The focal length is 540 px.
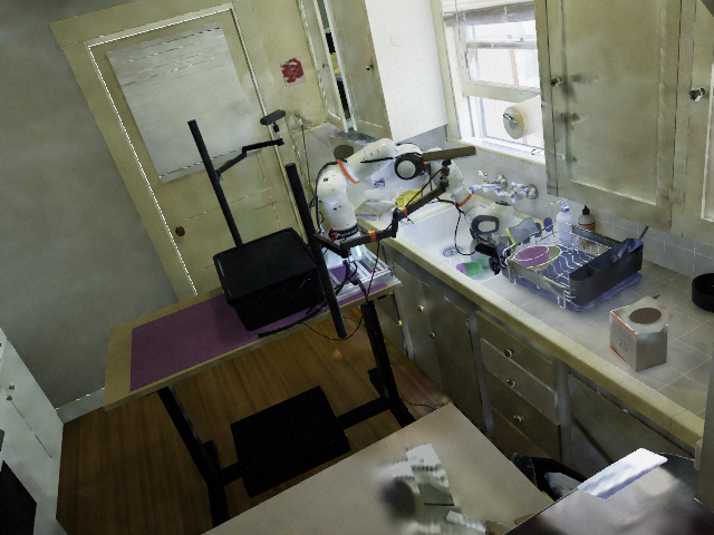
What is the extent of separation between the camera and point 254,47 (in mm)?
3141

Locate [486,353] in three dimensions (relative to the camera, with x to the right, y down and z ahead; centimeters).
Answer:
(50.6, 33.7, 211.2)

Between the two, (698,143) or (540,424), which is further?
(540,424)

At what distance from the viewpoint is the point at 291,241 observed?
239.6 centimetres

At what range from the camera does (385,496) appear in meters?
1.330

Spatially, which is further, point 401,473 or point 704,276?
point 704,276

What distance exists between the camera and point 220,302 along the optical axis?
242.0 cm

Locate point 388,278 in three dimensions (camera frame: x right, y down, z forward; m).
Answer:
(0.130, 0.043, 2.221)

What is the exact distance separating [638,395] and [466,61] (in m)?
1.775

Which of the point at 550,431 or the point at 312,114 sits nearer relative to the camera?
the point at 550,431

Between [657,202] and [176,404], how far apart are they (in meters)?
1.959

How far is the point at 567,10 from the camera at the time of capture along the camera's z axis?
4.803ft

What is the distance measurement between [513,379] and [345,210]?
937 mm

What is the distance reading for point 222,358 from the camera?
203.2 cm

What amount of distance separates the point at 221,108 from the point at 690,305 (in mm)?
2616

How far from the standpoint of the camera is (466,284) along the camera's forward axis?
2.067 metres

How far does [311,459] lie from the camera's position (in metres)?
2.470
